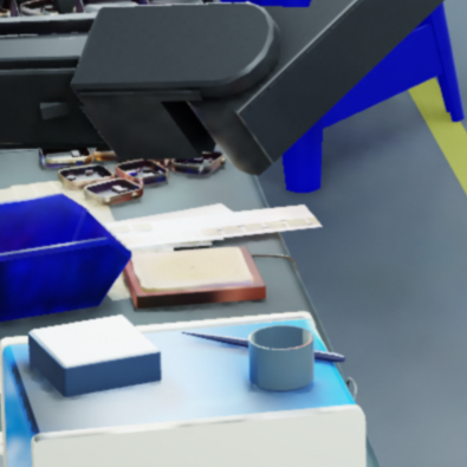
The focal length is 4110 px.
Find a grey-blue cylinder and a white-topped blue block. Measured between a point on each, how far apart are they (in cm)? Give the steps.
Grey-blue cylinder: at (284, 363), depth ≈ 286.3 cm
White-topped blue block: at (98, 346), depth ≈ 289.2 cm
Difference in the image plane ≈ 13.2 cm
Depth difference = 289.2 − 286.3 = 2.9 cm
Total distance = √(difference in the image plane² + depth difference²) = √(13.2² + 2.9²) = 13.5 cm
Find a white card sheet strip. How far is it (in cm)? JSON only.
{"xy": [202, 229], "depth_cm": 348.6}
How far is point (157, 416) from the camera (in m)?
2.838
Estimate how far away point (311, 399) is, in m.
2.865
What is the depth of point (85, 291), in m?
3.323
